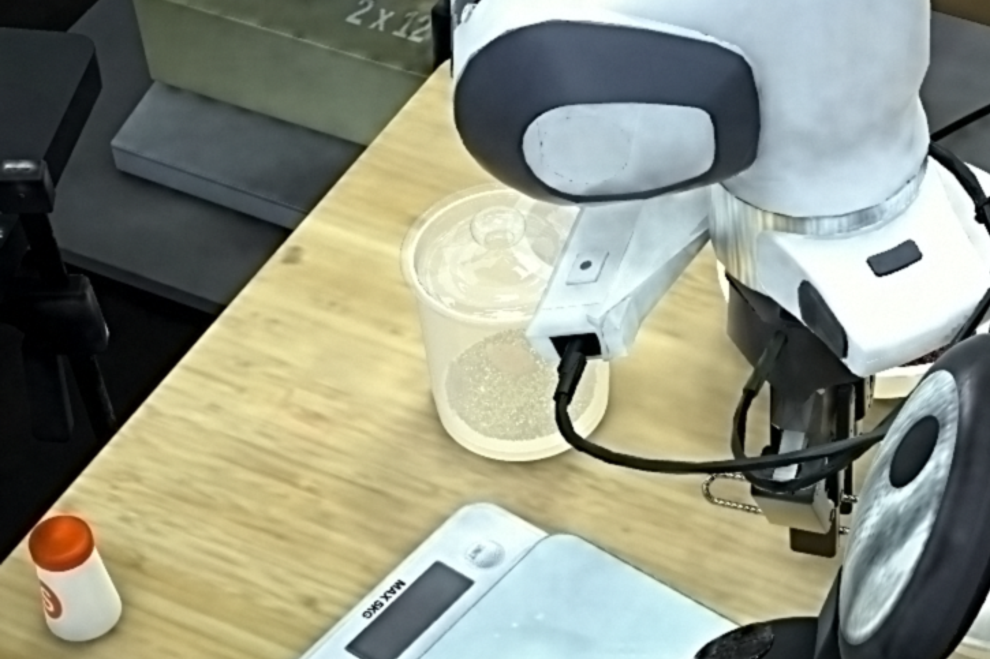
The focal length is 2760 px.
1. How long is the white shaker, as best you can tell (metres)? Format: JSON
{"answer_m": 0.06}
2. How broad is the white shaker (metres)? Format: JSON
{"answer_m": 0.03}
